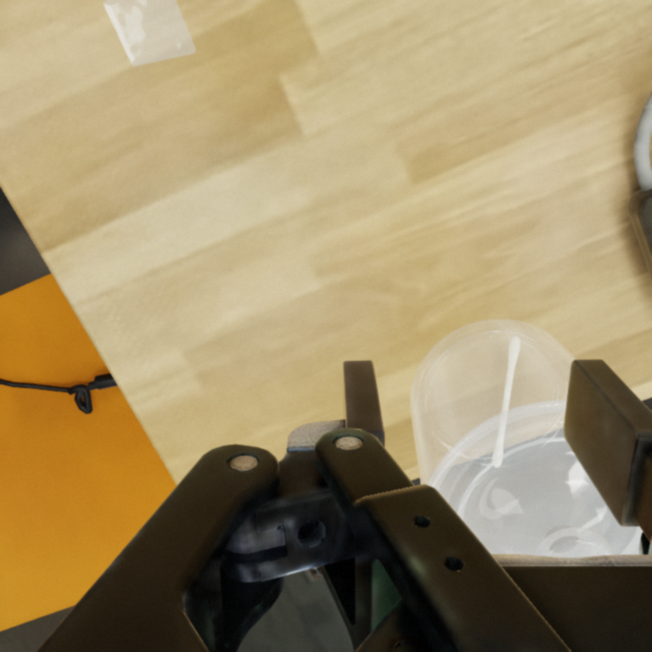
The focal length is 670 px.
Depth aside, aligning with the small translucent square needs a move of 10 cm to the left and 9 cm up.
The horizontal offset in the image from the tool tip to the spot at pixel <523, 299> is 5 cm to the right.
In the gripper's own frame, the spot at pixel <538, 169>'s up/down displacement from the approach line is 3 cm up.
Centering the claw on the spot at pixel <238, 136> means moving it 7 cm to the left and 5 cm up.
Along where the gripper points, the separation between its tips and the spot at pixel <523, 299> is 15 cm.
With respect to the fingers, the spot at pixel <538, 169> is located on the right.
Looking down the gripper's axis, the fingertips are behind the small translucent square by 14 cm.
